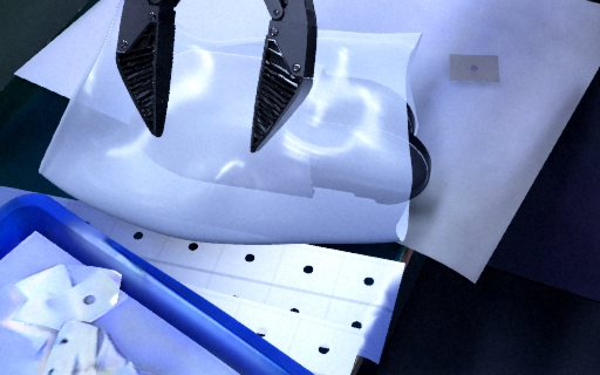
Query: How far is the white scrap near 48,300 from me, looking through this camera?
a. 62.9 cm b. 113.2 cm c. 35.0 cm
Result: a
Query: In terms of distance to the camera, which is greater: the spot at pixel 222,339 or the light grey square near 462,63?
a. the spot at pixel 222,339 b. the light grey square near 462,63
Result: b
Query: Which is nearer in depth, the spot at pixel 584,322 or the spot at pixel 503,191?
a. the spot at pixel 503,191 b. the spot at pixel 584,322
Result: a
Query: Not the pixel distance, the real one: how far is the spot at pixel 376,279 from the light grey square near 462,63?
a. 25.6 cm b. 54.6 cm
Result: a
Query: How far is the spot at pixel 376,279 from where the picture was taken?
a. 31.6 cm b. 64.5 cm
Result: b
Query: depth of the spot at pixel 506,345
a. 105.2 cm b. 51.3 cm
Result: a
Query: depth from camera for the spot at pixel 47,217
a. 146.5 cm b. 319.9 cm c. 30.7 cm d. 67.1 cm
Result: d
Query: So how far away from us is the spot at pixel 164,72 in this picture?
a. 29.8 cm b. 89.1 cm c. 17.2 cm d. 51.5 cm
Result: d
